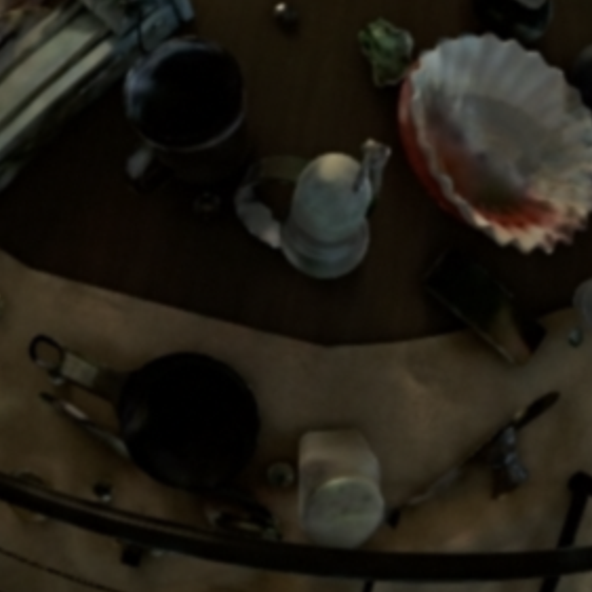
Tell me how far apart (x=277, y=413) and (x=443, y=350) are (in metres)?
0.124

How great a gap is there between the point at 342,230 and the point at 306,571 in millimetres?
154

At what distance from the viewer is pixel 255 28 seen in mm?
328

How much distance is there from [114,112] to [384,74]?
0.208m

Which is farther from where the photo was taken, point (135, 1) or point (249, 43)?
point (249, 43)

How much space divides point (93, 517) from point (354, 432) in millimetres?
182

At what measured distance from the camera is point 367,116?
0.326 meters

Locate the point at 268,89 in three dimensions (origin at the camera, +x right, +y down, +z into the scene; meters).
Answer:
(-0.018, -0.156, 0.325)

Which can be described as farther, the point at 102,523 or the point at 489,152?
the point at 489,152

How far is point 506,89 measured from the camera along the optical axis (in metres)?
0.293

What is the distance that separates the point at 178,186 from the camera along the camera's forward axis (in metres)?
0.321

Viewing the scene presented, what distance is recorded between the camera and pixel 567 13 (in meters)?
0.335

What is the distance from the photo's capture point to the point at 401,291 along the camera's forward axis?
321 millimetres

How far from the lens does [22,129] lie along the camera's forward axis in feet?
0.929

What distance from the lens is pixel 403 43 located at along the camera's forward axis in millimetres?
294

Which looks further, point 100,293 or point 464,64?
point 100,293

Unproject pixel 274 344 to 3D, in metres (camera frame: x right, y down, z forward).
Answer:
(-0.014, 0.033, 0.315)
